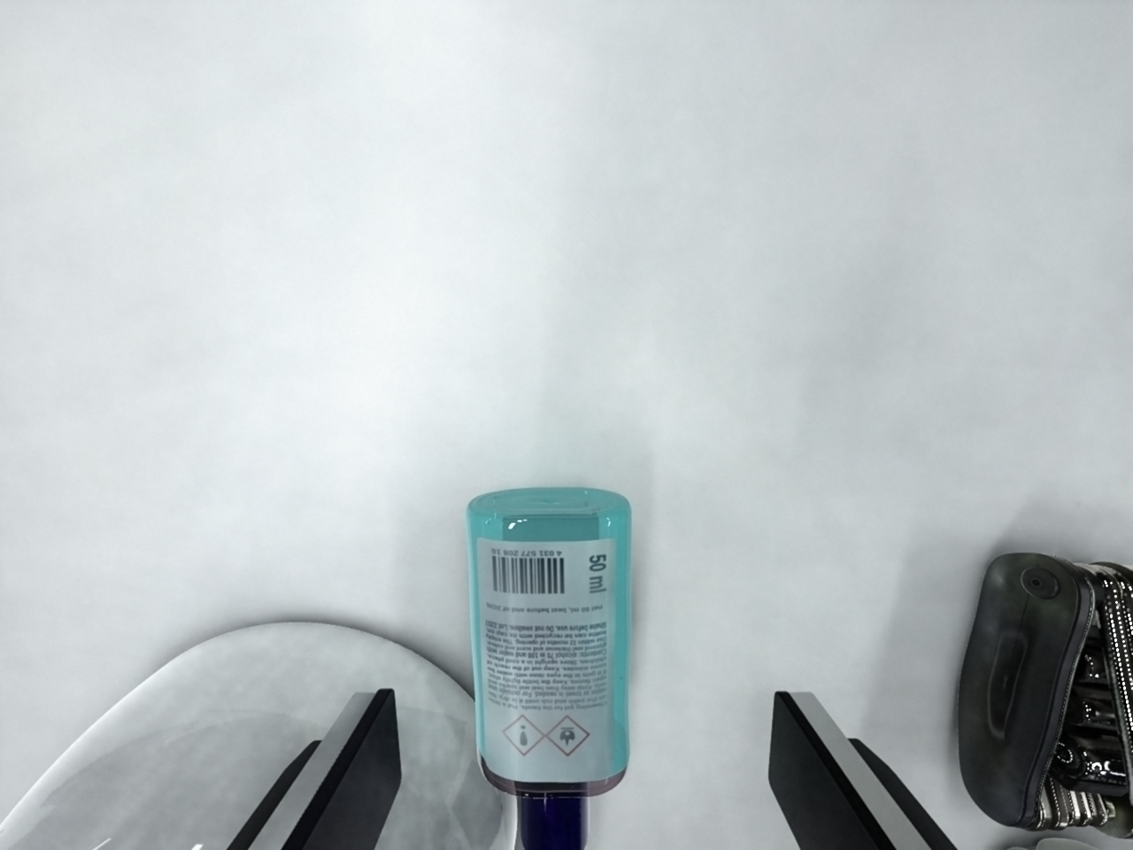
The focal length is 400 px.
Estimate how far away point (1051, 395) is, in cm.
13.3
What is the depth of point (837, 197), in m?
0.125
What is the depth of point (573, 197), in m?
0.124
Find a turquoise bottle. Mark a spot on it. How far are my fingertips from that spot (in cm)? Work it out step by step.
Where the fingertips would meet: at (584, 690), depth ~ 8.9 cm
Turquoise bottle: at (577, 595), depth ~ 10.7 cm
Ahead = object depth - fingertip depth = 10.7 - 8.9 = 1.8 cm
Right of the fingertips ~ -0.1 cm
Down from the fingertips ~ -1.4 cm
Straight-line distance = sqrt(ahead**2 + right**2 + down**2) = sqrt(1.8**2 + (-0.1)**2 + (-1.4)**2) = 2.3 cm
